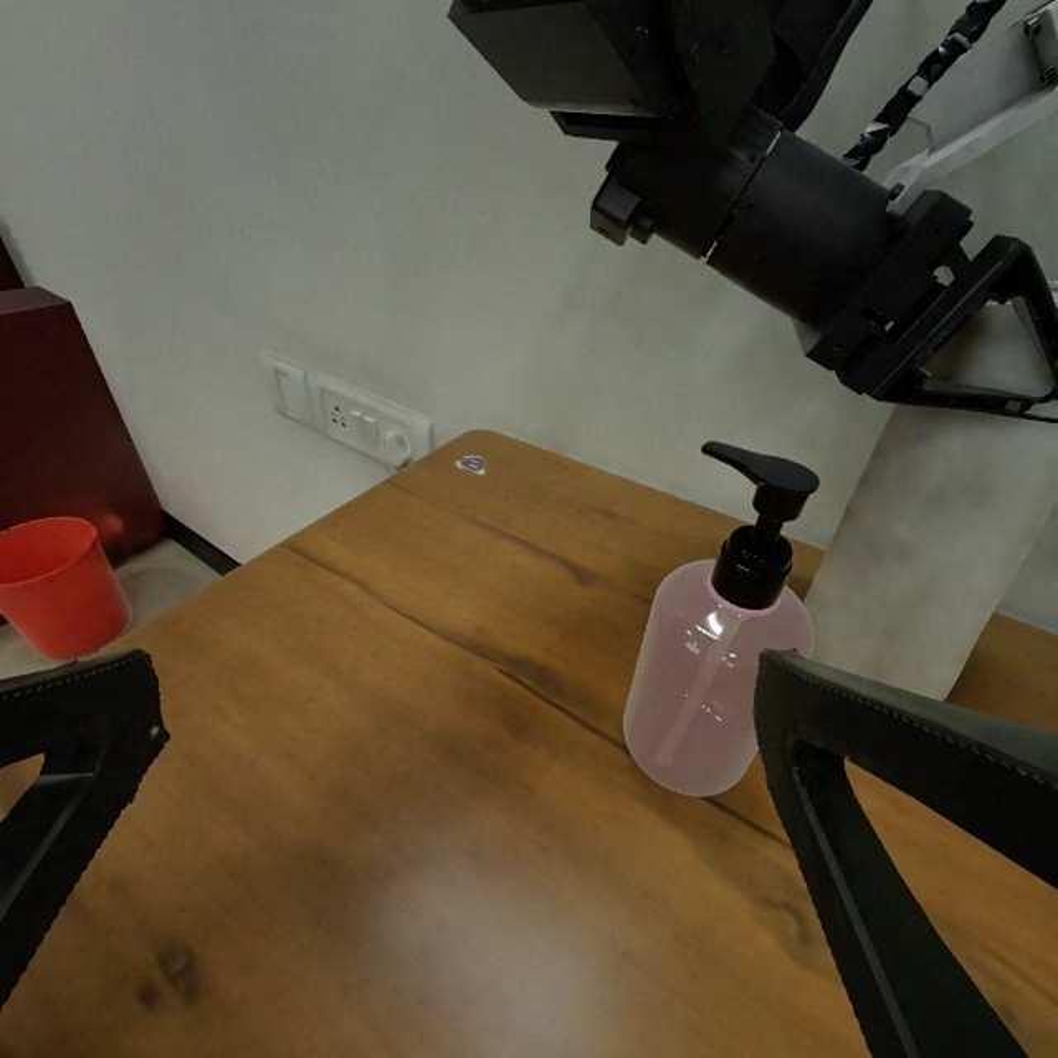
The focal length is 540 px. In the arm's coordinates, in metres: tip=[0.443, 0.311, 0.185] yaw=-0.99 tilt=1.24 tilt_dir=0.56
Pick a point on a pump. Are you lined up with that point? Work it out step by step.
Pump: pixel (752, 556)
Spot straight below the gripper: (479, 993)
Gap right in the picture: about 0.094 m
Gap up in the picture: about 0.095 m
Picture right, in the arm's axes = (cos(yaw), sin(yaw)) = (cos(-0.99), sin(-0.99)) = (0.549, -0.836)
Picture up, in the arm's axes = (-sin(yaw), cos(yaw)) = (0.836, 0.549)
Move = gap right * picture right + gap up * picture up = 0.094 * (0.549, -0.836) + 0.095 * (0.836, 0.549) = (0.131, -0.026) m
Goal = tip + move = (0.443, 0.311) + (0.131, -0.026) = (0.574, 0.285) m
Distance to move = sqrt(0.131^2 + (-0.026)^2) = 0.134 m
Lined up (within 0.02 m)? 0.134 >= 0.02, so no
